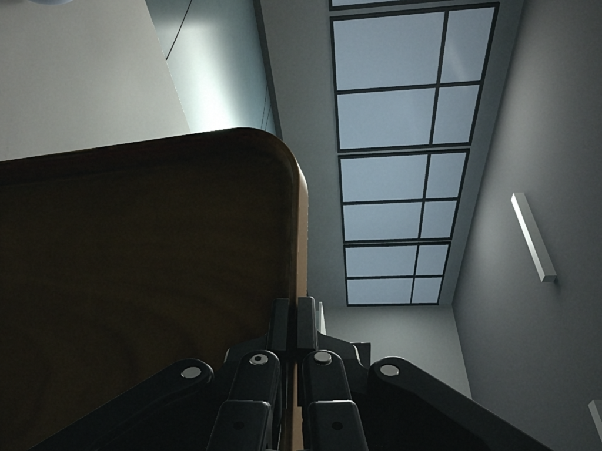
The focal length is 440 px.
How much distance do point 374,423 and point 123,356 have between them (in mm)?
123

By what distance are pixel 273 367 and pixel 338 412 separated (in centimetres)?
2.8

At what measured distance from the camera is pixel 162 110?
2.633ft

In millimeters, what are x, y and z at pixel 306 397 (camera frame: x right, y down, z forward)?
(1, 44, 114)

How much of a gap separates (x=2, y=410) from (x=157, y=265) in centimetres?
9.4

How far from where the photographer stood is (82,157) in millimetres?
239

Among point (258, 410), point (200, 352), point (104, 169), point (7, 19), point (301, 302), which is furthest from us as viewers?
point (7, 19)

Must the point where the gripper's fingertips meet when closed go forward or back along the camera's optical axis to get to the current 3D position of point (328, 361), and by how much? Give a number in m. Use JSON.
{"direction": "back", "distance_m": 0.048}

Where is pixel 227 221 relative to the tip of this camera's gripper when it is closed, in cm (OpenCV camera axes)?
(-3.1, -3.9, 3.4)

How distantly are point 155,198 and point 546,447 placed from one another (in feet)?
0.628

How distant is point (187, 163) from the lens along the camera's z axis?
0.229 metres

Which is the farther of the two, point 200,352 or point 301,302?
point 200,352

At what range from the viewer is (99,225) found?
0.228m

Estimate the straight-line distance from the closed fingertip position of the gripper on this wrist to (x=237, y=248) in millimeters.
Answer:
46

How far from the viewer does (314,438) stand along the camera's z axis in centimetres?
9.6

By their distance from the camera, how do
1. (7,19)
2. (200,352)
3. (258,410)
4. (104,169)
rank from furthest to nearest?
(7,19), (104,169), (200,352), (258,410)

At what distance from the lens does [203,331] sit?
19.0cm

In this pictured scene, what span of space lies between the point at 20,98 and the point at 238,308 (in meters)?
0.406

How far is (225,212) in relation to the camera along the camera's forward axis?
211 millimetres

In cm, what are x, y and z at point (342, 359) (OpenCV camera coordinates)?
(1.3, 4.1, 13.6)

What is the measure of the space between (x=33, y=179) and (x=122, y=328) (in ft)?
0.379

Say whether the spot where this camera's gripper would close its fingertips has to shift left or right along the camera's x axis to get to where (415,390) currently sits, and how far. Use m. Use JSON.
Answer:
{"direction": "right", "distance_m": 0.032}

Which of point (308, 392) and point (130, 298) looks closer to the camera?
point (308, 392)

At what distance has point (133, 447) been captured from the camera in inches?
4.20

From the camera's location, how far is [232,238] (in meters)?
0.204

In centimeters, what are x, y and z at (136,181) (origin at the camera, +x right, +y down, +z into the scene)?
(-8.6, -2.3, 23.3)
